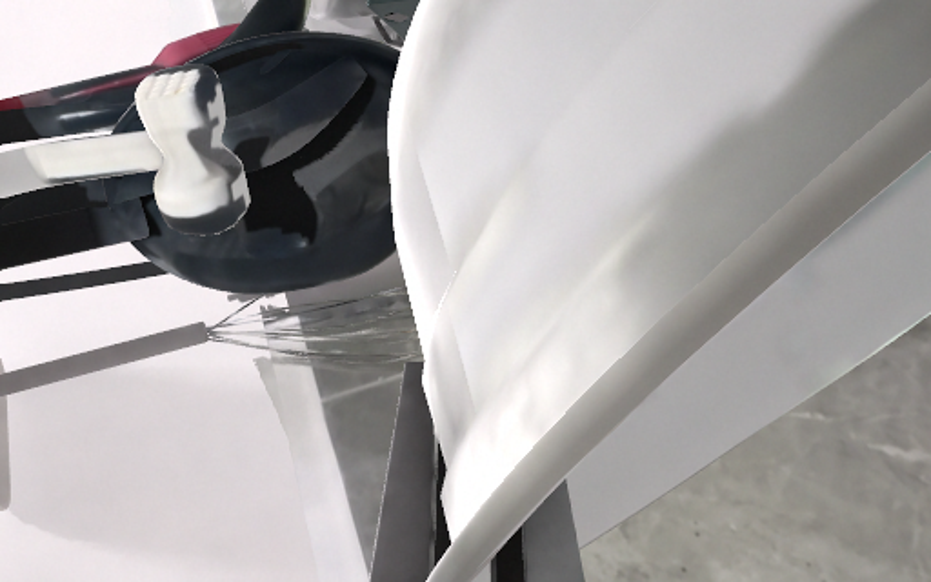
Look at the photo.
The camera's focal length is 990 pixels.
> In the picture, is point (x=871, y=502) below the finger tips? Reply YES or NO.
YES
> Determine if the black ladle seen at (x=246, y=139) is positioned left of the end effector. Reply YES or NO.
YES
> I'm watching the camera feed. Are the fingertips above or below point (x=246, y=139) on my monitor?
below
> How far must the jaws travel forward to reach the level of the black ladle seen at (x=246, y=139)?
about 359 mm
